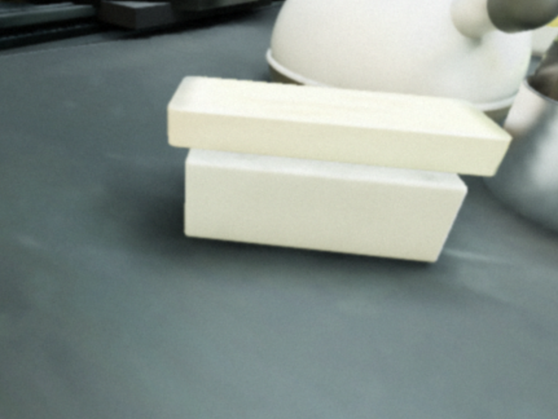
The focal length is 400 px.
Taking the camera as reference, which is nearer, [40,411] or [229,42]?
[40,411]

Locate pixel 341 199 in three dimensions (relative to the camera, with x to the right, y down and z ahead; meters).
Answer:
(0.014, -0.003, 0.098)

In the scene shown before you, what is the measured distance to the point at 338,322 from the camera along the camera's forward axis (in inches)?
3.60

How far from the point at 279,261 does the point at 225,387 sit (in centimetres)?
3.5

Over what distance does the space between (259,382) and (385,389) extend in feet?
0.076

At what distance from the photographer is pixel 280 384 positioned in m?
0.078

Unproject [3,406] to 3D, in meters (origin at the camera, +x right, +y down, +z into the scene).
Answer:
(-0.046, 0.033, 0.064)

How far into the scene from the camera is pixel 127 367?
7.4 centimetres

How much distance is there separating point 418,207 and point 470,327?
27 mm

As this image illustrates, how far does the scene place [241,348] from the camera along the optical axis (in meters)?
0.082

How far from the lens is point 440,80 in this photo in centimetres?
16.2

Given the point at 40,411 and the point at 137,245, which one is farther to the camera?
the point at 137,245

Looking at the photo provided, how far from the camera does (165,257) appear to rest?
9.8 centimetres

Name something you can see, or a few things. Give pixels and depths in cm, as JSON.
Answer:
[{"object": "pale cream block", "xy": [329, 115], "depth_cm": 9.5}, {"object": "white block", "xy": [317, 210], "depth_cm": 9.9}]

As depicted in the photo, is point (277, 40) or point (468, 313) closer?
point (468, 313)

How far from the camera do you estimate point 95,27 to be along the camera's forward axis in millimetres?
268

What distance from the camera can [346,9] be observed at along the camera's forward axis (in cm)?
16.1

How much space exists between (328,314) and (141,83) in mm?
157
